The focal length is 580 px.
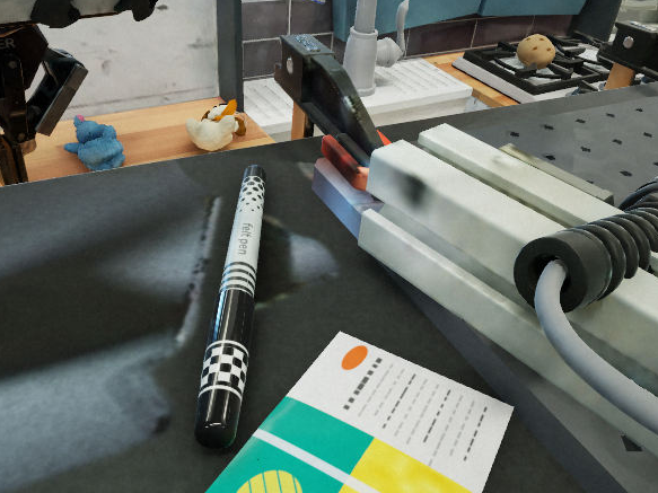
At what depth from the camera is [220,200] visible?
24.8cm

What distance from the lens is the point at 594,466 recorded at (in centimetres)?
14.9

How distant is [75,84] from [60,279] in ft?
0.919

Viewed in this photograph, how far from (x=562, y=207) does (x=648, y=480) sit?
3.00 inches

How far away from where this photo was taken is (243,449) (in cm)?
15.2

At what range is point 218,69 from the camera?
26.26 inches

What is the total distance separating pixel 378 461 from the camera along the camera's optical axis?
5.93 inches

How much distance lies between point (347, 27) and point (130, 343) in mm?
630

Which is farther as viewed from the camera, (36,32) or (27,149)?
(27,149)

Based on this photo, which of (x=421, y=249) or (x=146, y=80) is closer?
(x=421, y=249)

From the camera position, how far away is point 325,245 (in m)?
0.229

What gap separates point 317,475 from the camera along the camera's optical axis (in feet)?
0.481

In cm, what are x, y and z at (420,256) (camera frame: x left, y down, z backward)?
(-3.0, 0.3, -18.9)

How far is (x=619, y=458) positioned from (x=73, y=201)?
8.40 inches

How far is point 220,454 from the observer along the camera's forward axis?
15.4 cm

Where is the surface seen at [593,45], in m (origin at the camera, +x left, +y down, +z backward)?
(-0.438, -0.333, -0.945)

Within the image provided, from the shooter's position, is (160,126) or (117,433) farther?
(160,126)
